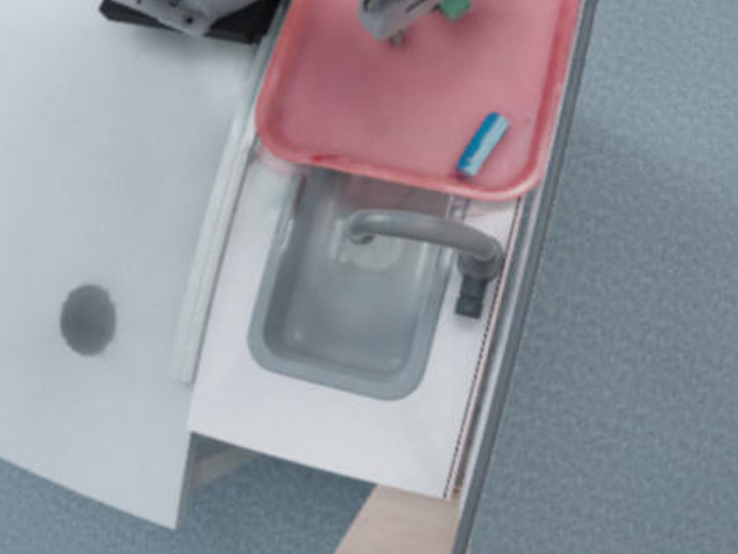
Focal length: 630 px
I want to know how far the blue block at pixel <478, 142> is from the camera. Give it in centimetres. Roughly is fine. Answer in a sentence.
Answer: From the viewpoint of this photo, the blue block at pixel <478, 142> is 60 cm away.
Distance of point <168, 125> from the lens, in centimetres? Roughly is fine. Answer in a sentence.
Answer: Point <168, 125> has a depth from the camera of 69 cm.
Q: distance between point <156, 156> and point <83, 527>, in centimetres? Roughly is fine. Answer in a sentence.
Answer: The real-world distance between point <156, 156> and point <83, 527> is approximately 115 cm.
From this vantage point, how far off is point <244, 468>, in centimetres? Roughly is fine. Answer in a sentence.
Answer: The photo places point <244, 468> at a depth of 137 cm.
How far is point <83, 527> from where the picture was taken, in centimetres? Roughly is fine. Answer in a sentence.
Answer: From where the picture was taken, point <83, 527> is about 141 cm away.
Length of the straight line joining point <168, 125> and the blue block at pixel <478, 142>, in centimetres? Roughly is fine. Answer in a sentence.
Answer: Point <168, 125> and the blue block at pixel <478, 142> sit about 35 cm from each other.
